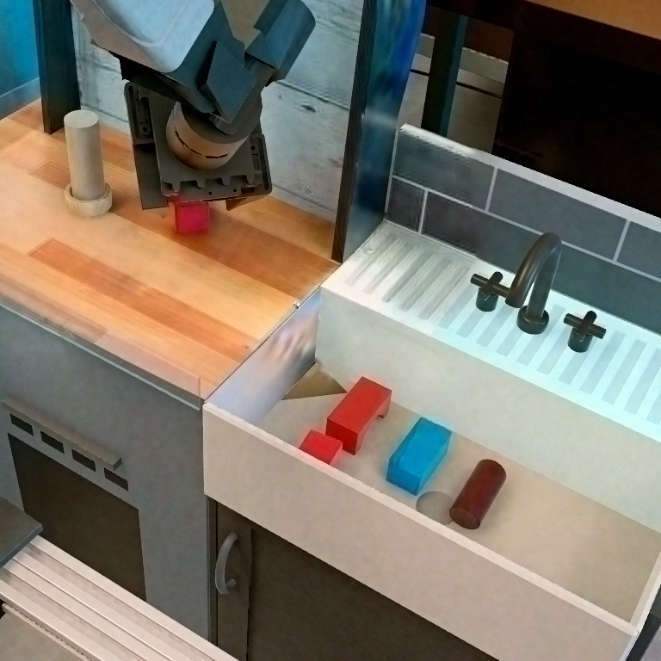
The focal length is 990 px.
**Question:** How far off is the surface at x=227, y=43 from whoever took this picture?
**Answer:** 62.6 cm.

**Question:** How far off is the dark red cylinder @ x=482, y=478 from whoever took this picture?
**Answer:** 78.8 cm.

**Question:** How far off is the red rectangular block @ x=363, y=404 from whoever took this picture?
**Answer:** 83.4 cm.

